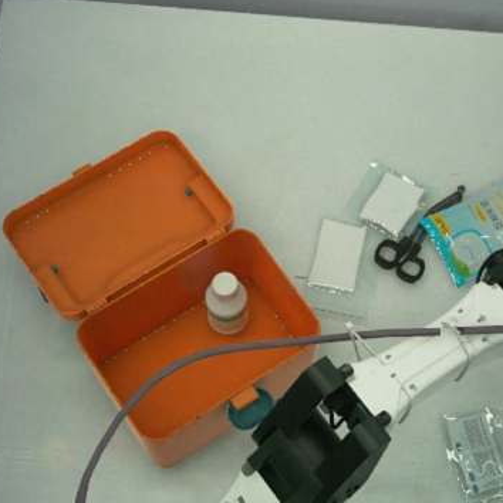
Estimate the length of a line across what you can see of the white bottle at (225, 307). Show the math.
Real size ≈ 4.3 cm
Edge pixels: (207, 309), (247, 306)
Size in the image = sqrt((247 - 207)^2 + (309 - 306)^2) = 40 px
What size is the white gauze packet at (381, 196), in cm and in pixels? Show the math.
Real size ≈ 8.9 cm
Edge pixels: (358, 185), (423, 217)
Size in the image = sqrt((423 - 358)^2 + (217 - 185)^2) = 72 px
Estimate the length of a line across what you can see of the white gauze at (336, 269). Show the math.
Real size ≈ 7.9 cm
Edge pixels: (311, 263), (377, 280)
Size in the image = sqrt((377 - 311)^2 + (280 - 263)^2) = 68 px
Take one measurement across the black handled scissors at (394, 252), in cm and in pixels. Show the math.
Real size ≈ 5.0 cm
Edge pixels: (375, 251), (417, 254)
Size in the image = sqrt((417 - 375)^2 + (254 - 251)^2) = 42 px
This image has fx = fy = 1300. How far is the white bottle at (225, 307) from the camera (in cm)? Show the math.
Depth = focal length * real size / size in the image = 1300 * 4.3 / 40 = 139.8 cm
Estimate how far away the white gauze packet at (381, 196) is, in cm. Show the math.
Depth = focal length * real size / size in the image = 1300 * 8.9 / 72 = 160.7 cm
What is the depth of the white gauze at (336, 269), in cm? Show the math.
Depth = focal length * real size / size in the image = 1300 * 7.9 / 68 = 151.0 cm
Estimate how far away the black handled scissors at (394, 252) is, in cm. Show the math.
Depth = focal length * real size / size in the image = 1300 * 5.0 / 42 = 154.8 cm
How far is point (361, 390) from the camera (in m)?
1.088
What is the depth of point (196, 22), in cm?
163.4
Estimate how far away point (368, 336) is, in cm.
113.1
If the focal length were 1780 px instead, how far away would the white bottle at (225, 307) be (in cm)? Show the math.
Depth = focal length * real size / size in the image = 1780 * 4.3 / 40 = 191.3 cm
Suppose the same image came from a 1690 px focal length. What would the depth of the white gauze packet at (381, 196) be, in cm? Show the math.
Depth = focal length * real size / size in the image = 1690 * 8.9 / 72 = 208.9 cm
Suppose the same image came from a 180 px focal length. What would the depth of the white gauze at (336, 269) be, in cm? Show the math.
Depth = focal length * real size / size in the image = 180 * 7.9 / 68 = 20.9 cm
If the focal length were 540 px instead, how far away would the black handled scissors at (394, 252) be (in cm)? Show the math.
Depth = focal length * real size / size in the image = 540 * 5.0 / 42 = 64.3 cm
